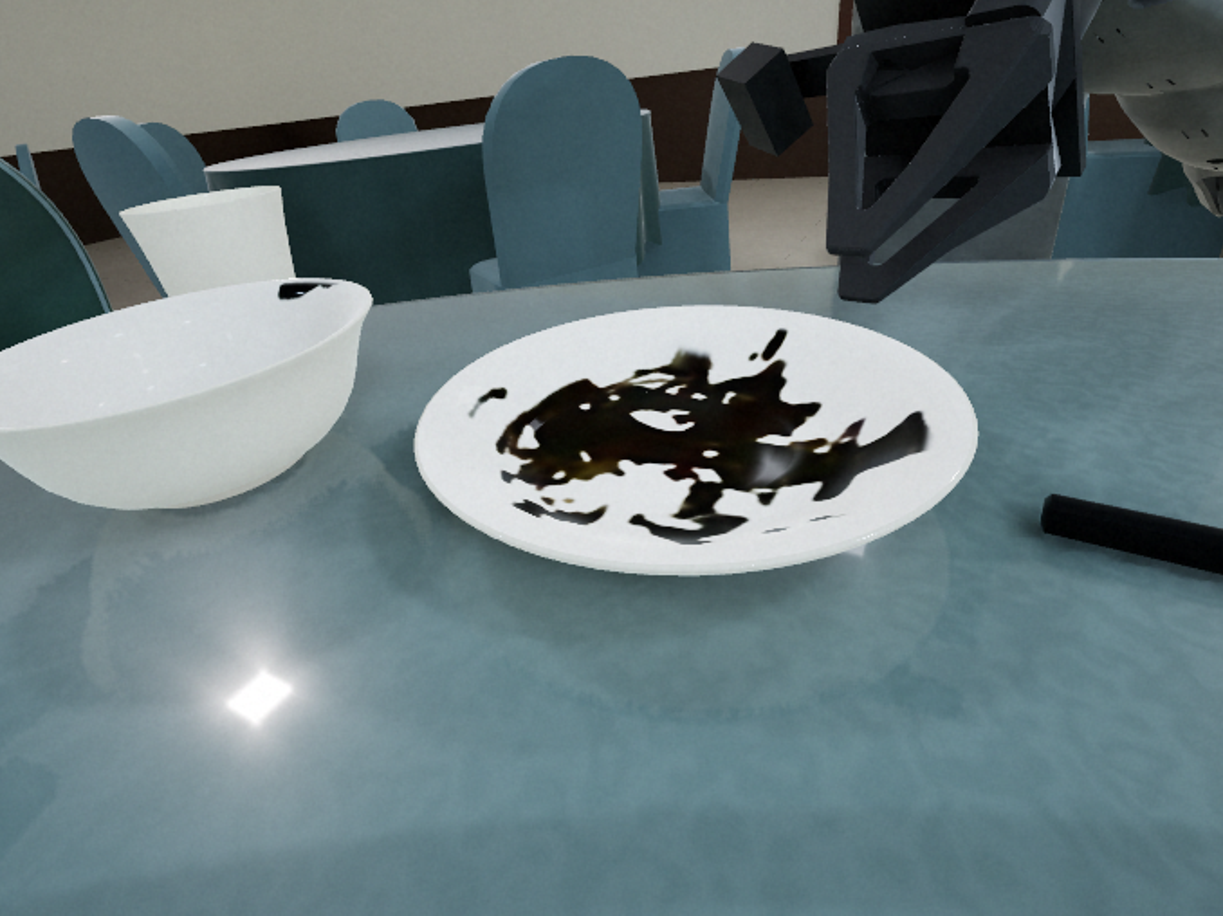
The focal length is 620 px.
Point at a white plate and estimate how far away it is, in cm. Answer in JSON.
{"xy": [754, 393], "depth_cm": 20.1}
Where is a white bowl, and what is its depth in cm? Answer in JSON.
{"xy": [235, 422], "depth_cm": 15.9}
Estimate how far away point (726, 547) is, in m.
0.117
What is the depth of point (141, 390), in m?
0.223
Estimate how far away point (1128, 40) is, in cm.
30.1
